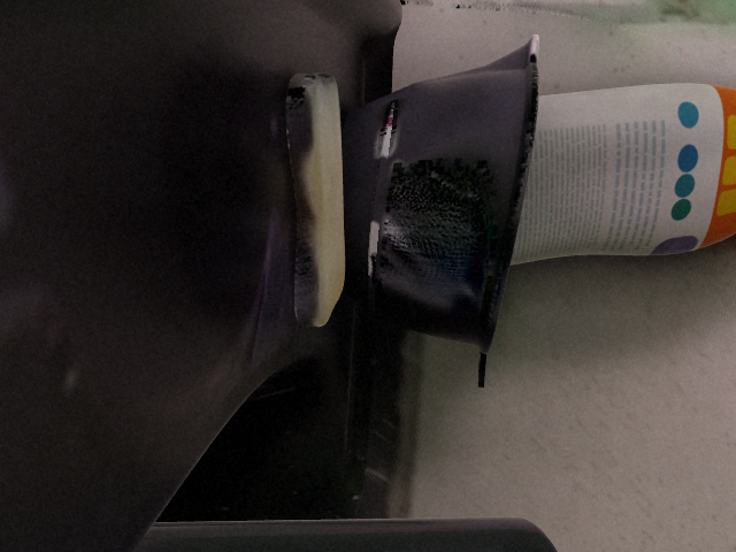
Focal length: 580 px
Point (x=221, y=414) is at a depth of 5.5 inches.
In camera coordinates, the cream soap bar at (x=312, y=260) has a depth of 7.7 inches.
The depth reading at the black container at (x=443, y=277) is 9.5 inches.
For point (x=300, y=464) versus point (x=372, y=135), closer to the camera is point (x=372, y=135).
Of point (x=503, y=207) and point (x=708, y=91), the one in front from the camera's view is point (x=503, y=207).
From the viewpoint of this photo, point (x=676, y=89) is 11.2 inches away.
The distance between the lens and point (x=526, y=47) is 10.1 inches.
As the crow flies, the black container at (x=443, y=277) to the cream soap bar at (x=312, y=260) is 2.7 inches.
